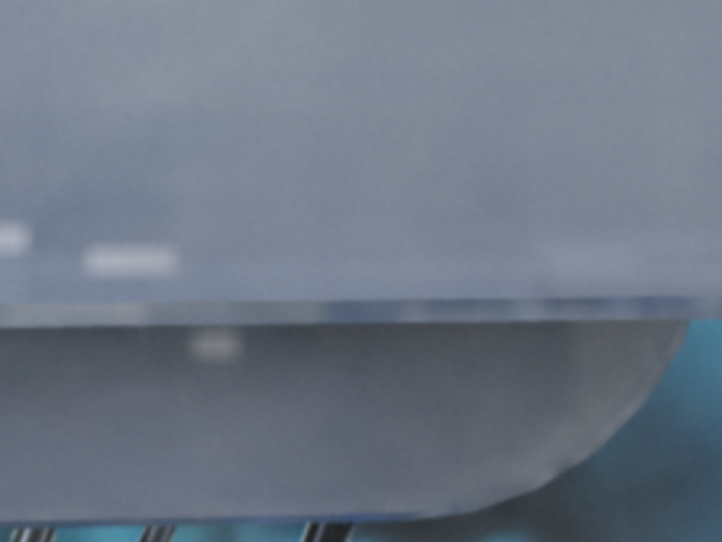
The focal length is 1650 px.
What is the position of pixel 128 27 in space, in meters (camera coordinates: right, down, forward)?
(-0.008, -0.008, 0.057)

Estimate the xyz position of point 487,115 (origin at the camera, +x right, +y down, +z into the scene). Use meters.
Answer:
(0.004, -0.005, 0.058)

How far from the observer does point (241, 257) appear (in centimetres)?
5.8

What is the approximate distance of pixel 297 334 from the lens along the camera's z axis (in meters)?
0.133

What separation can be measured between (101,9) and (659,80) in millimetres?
20

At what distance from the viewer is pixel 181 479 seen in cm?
13.4

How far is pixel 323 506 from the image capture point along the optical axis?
0.136 meters

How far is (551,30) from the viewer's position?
0.191 ft

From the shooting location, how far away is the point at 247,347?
0.436 ft

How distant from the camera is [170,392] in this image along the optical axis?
0.133m

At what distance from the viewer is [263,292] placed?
59mm

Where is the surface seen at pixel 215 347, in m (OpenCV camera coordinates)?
(-0.012, 0.006, 0.133)

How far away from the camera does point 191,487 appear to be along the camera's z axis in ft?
0.440
